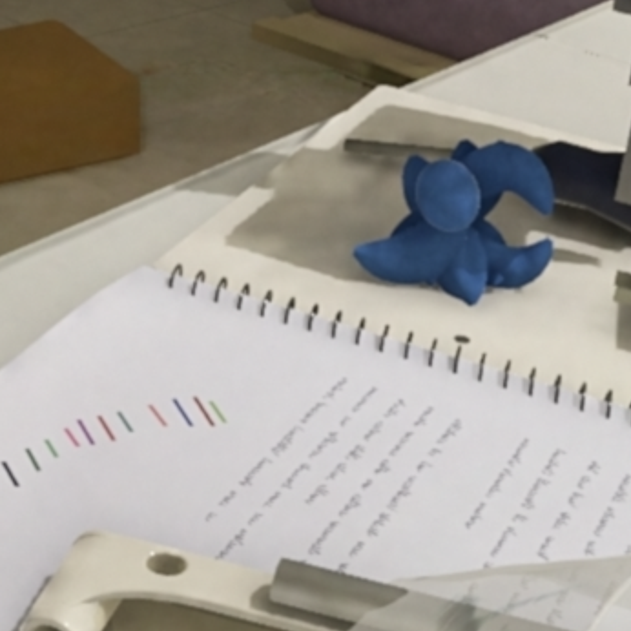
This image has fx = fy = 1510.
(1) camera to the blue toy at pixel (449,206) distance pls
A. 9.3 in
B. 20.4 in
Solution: B
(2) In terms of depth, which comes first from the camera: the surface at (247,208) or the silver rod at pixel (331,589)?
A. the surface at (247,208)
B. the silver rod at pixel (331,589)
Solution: B
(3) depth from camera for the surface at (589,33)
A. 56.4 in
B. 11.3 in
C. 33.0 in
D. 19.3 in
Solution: C
